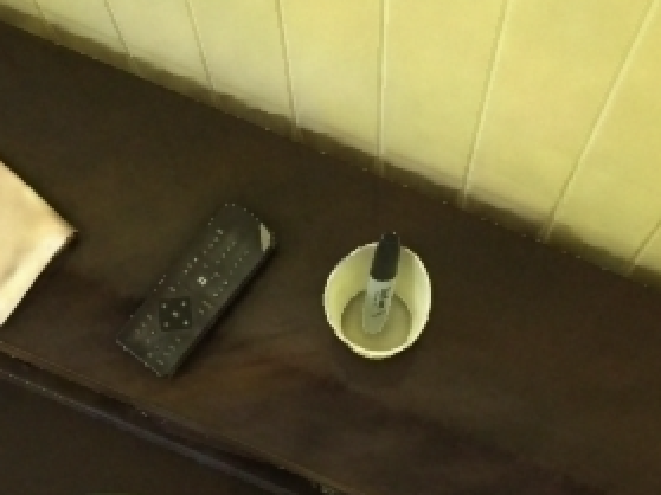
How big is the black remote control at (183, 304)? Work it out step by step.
Real size ≈ 15.9 cm
Edges: (139, 360), (255, 217)
Size in pixels = √((255 - 139)² + (360 - 217)²) = 184 px
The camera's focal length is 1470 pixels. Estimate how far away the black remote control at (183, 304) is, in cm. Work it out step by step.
Depth = focal length · real size / size in pixels = 1470 · 15.9 / 184 = 127.0 cm
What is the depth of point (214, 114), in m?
1.310
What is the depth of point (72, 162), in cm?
130.1
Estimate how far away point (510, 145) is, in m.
1.175
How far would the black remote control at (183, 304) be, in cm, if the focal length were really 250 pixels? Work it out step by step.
Depth = focal length · real size / size in pixels = 250 · 15.9 / 184 = 21.6 cm
